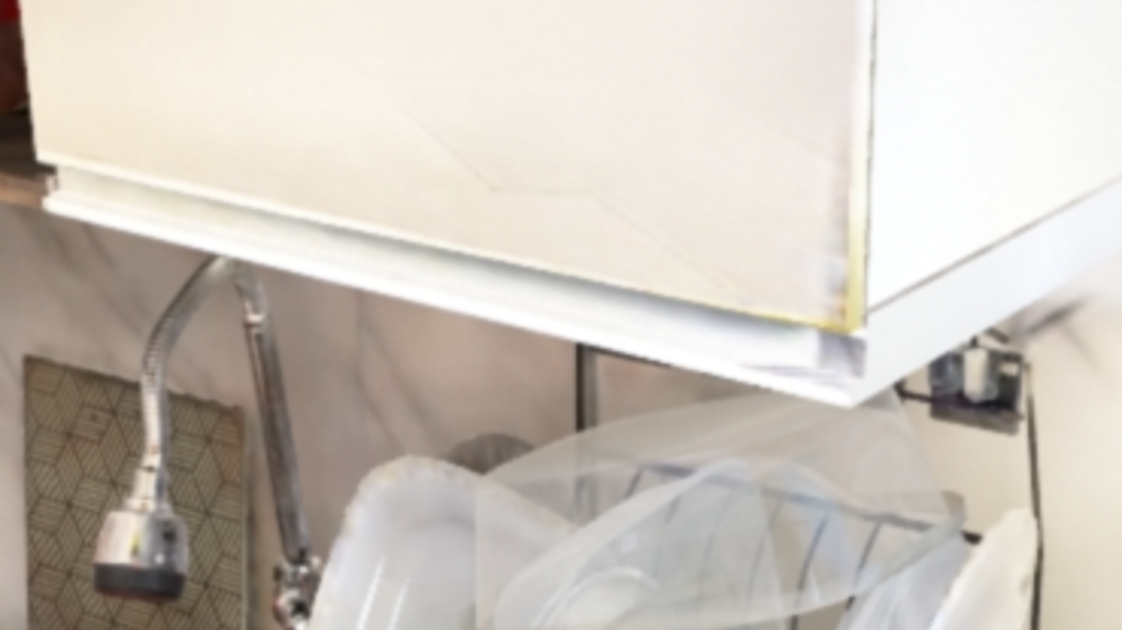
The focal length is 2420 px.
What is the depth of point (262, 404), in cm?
141.3
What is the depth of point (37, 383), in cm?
162.0
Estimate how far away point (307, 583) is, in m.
1.375
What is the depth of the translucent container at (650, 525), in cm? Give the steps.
True span ≈ 21.8 cm
Endpoints: (476, 555), (936, 478)
Apparent span = sqrt((936 - 476)^2 + (555 - 478)^2) = 466 px
Depth = focal length * true span / apparent span = 2420 * 21.8 / 466 = 113.2 cm
